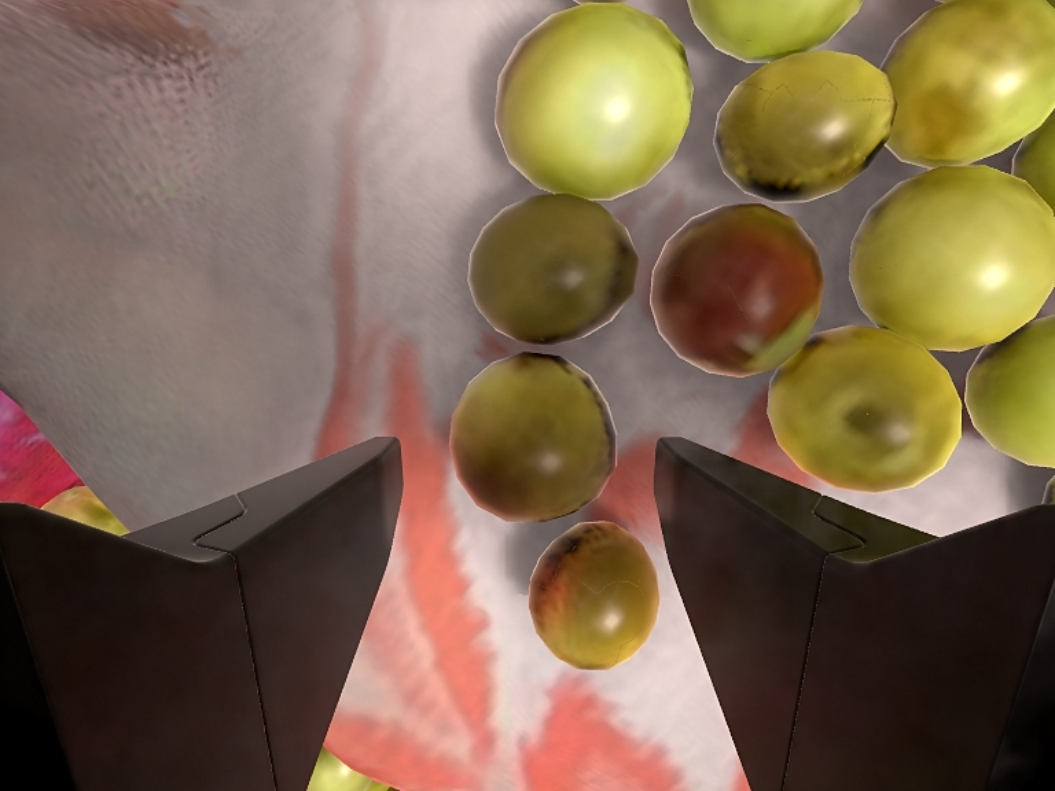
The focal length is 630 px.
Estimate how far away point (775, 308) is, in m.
0.108
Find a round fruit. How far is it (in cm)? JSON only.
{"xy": [557, 442], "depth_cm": 10.6}
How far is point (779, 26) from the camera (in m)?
0.111
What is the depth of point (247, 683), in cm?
6.0
